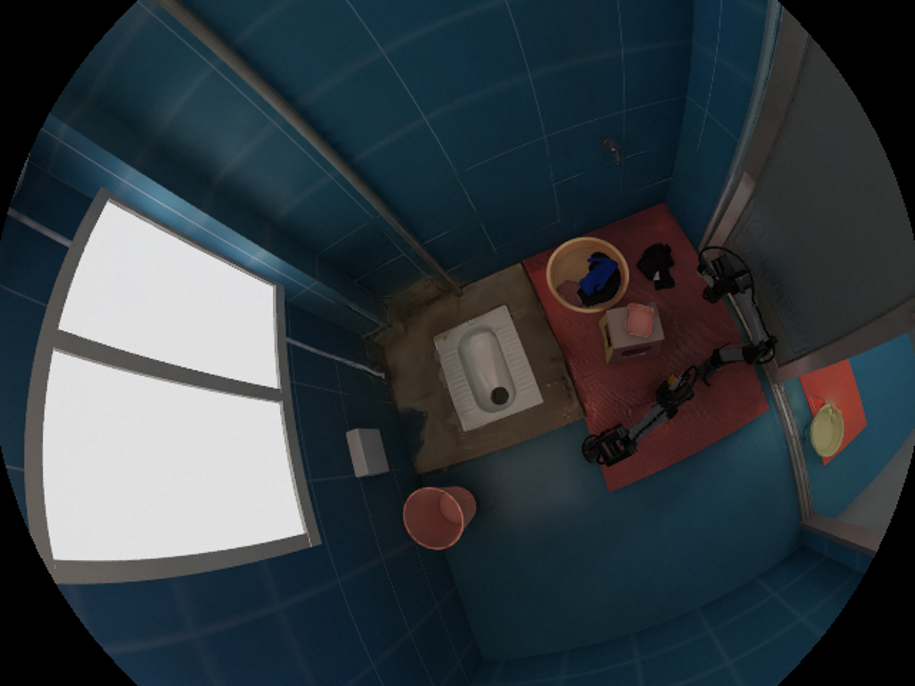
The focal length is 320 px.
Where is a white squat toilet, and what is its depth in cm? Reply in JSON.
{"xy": [471, 368], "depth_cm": 157.4}
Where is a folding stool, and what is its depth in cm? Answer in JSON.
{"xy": [615, 327], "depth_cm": 113.8}
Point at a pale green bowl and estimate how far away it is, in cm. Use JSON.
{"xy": [814, 425], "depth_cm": 76.9}
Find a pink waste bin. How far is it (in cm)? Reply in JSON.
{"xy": [442, 508], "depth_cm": 140.3}
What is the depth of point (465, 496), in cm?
127.0
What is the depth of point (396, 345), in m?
1.681
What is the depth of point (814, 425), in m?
0.769
